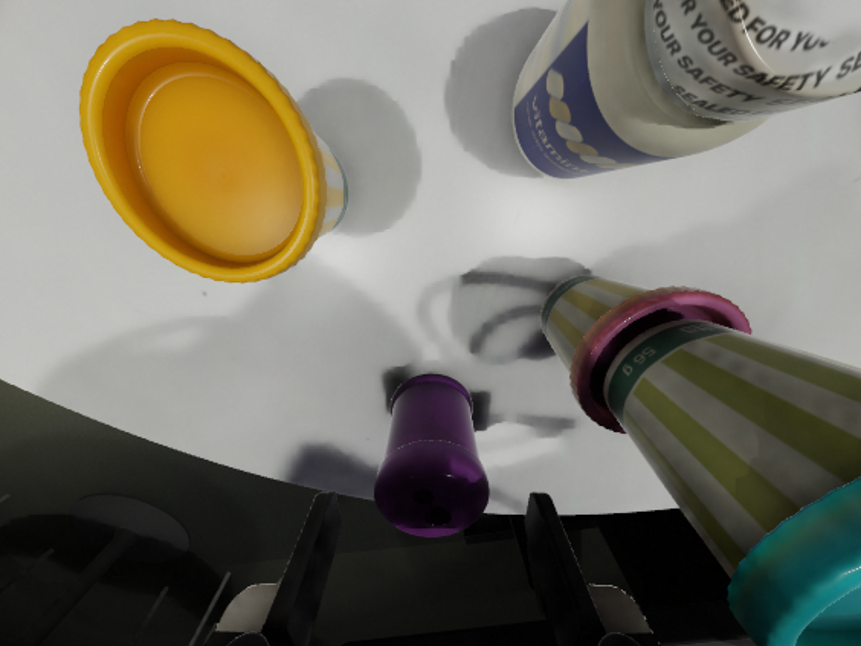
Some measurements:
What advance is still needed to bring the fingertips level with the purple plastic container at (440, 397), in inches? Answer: About 1.3in
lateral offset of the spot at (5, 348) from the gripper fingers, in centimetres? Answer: Left by 21.9cm
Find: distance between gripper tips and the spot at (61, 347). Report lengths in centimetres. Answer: About 20.1cm
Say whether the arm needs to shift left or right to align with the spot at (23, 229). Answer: Left
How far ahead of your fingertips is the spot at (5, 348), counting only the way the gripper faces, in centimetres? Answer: About 5.1cm
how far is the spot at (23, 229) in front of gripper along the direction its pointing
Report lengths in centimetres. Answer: About 5.1cm
